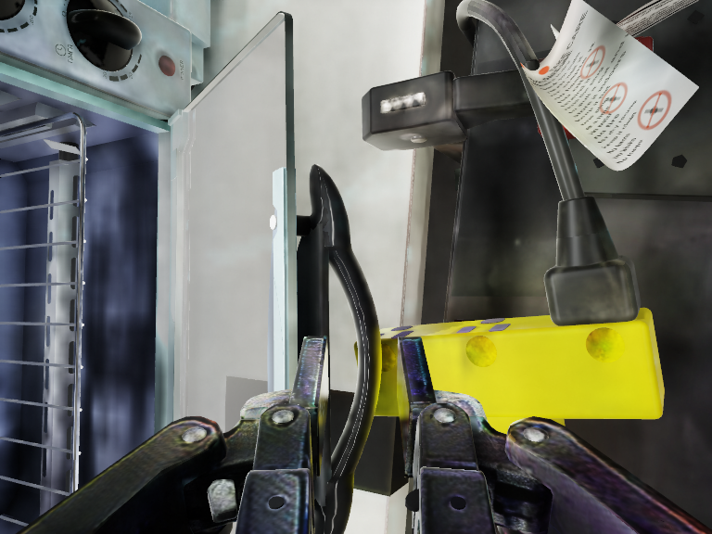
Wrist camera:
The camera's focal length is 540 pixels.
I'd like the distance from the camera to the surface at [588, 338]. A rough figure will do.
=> about 17 cm
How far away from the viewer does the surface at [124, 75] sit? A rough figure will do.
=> about 28 cm
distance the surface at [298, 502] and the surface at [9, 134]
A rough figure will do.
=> about 30 cm
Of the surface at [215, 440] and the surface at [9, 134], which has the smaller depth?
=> the surface at [215, 440]
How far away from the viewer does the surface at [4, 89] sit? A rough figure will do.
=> about 25 cm
